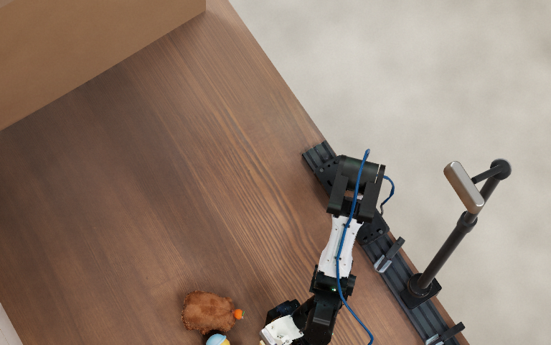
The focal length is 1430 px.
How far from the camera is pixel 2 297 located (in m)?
3.092

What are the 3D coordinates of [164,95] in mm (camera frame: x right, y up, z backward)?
(-251, 173, -3229)

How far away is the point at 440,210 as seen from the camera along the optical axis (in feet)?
12.928

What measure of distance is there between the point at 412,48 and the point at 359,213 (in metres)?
1.438

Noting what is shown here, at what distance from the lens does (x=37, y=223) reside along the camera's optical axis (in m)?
3.139

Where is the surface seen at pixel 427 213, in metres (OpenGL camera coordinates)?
(0.421, -0.112, -3.938)

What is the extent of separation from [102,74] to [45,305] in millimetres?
542

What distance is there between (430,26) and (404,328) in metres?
1.258

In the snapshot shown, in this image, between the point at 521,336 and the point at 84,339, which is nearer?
the point at 84,339

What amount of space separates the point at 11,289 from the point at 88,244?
19.2 cm

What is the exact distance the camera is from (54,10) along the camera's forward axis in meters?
2.799

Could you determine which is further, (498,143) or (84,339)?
(498,143)

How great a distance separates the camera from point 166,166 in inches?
125.34

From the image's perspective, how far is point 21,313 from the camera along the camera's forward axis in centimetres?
308.4

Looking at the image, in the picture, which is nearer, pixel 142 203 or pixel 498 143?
pixel 142 203

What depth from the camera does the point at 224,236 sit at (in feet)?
10.313

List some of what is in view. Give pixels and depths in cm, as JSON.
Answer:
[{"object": "brown plush toy", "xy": [201, 309], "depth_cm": 301.6}]

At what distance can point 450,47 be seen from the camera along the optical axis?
13.364 feet
